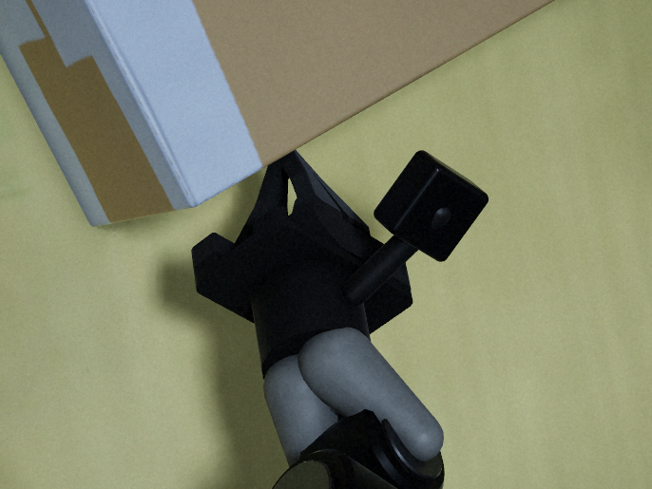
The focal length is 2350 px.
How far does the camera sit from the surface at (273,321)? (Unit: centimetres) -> Seen from the camera, the surface at (273,321) lies at a depth of 117.1 cm.
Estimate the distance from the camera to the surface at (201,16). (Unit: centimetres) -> The depth at the surface at (201,16) is 118.0 cm.
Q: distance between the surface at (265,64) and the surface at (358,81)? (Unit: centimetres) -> The distance of the surface at (265,64) from the surface at (358,81) is about 5.3 cm.
